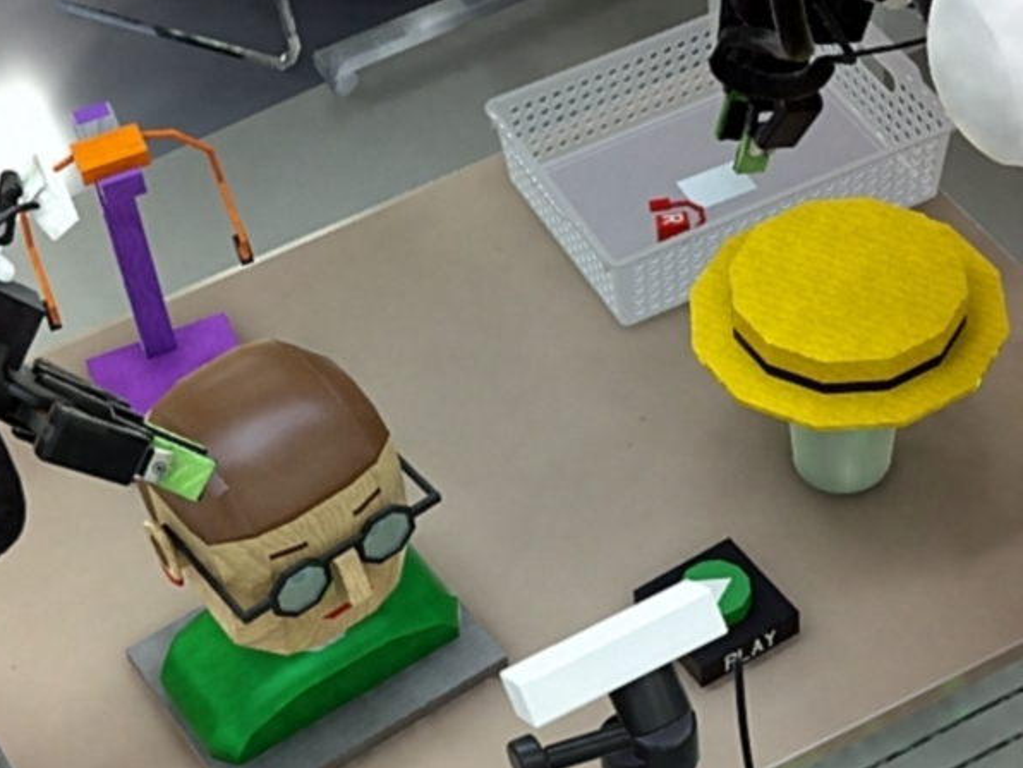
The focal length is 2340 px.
To fit around the hat, the fingers should spread 20cm.
From where the picture was taken, the hat is about 145cm away.
Of the two, the white basket and the neckband at pixel (126, 146), the one nearest the camera is the neckband.
